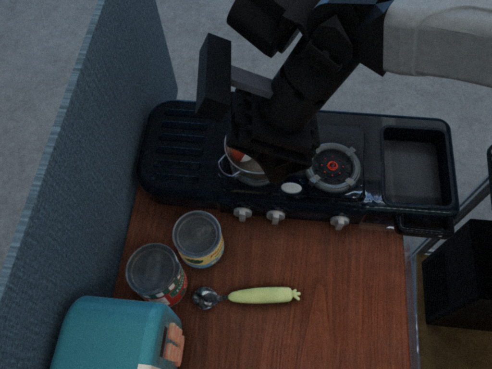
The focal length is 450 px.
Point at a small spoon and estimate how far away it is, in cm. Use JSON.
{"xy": [207, 301], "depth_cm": 61.2}
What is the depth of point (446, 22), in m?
0.29
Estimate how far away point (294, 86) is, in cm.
41.8
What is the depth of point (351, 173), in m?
0.64
